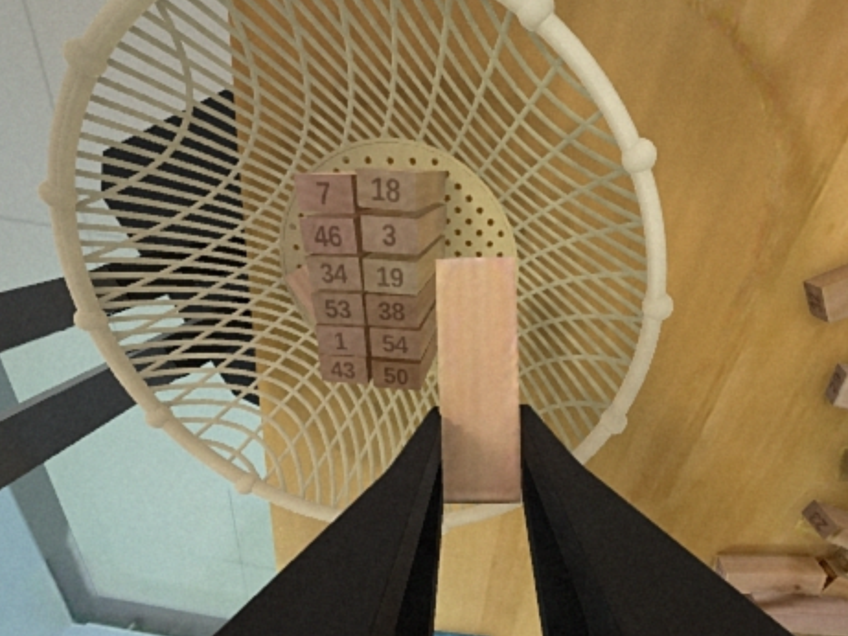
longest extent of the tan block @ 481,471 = 6.6 cm
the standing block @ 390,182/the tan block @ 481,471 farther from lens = the standing block
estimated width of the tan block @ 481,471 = 2.1 cm
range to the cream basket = 12.5 cm
